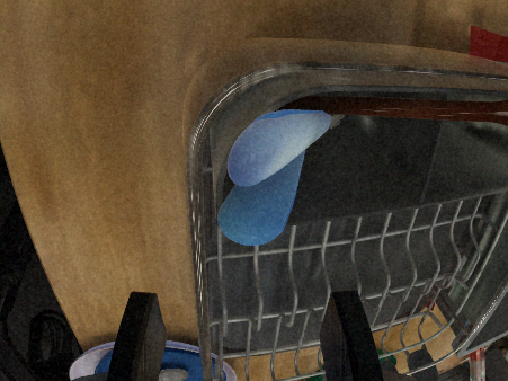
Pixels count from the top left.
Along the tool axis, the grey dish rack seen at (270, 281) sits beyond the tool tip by 180 millimetres.
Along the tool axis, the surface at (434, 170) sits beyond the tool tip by 95 millimetres.
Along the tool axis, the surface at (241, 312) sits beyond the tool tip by 179 millimetres.
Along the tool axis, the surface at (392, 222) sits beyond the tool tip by 195 millimetres.
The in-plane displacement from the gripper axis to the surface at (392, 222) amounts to 147 millimetres right and 128 millimetres down.
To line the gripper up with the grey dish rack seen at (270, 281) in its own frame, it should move 28 millimetres right and 187 millimetres down.
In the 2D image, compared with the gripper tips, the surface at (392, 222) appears higher.
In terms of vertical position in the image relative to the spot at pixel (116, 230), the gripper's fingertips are further down.
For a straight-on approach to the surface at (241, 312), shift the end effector 1 millimetre to the left and 238 millimetres down.
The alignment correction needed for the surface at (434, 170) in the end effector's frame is 108 millimetres right and 11 millimetres down.
